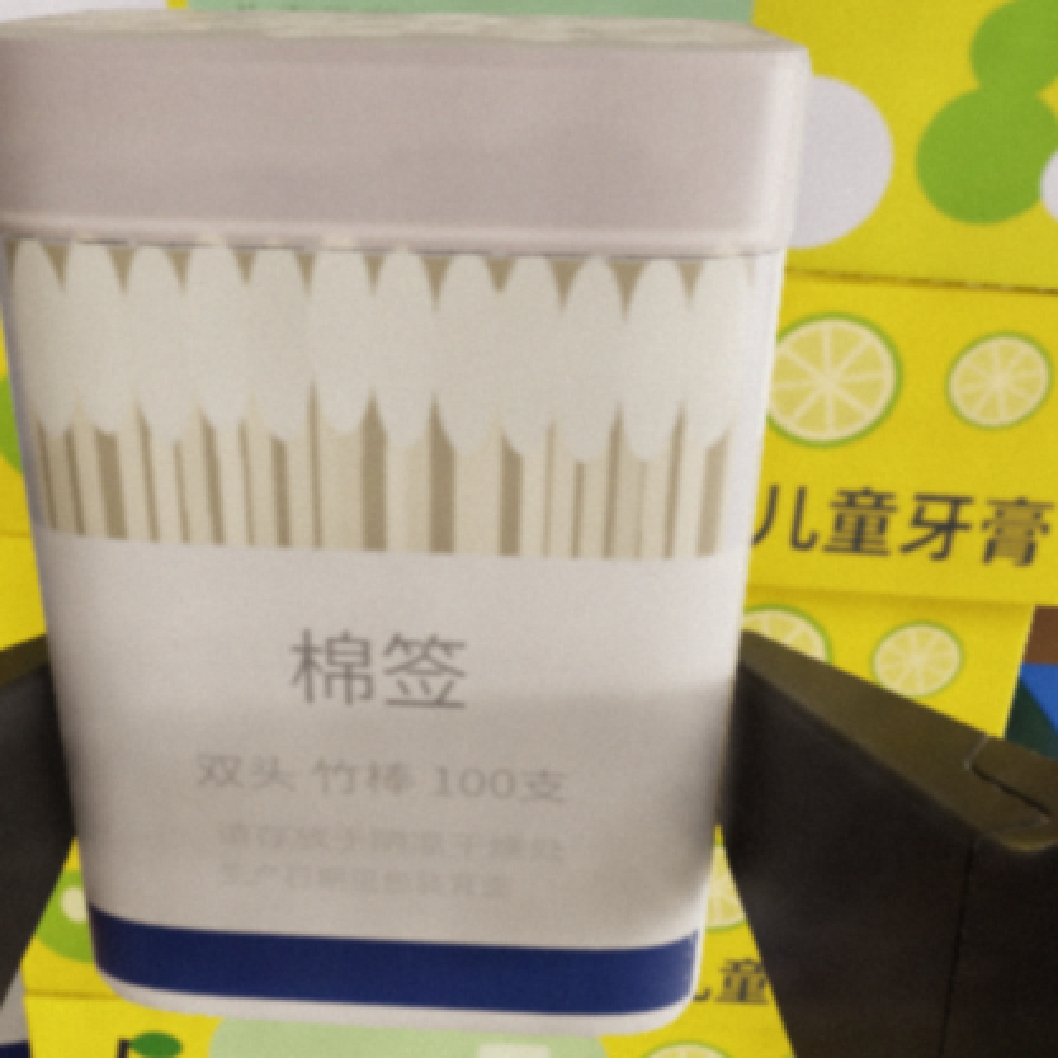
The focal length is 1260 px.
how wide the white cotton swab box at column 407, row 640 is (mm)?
54
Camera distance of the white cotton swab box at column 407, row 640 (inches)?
3.8
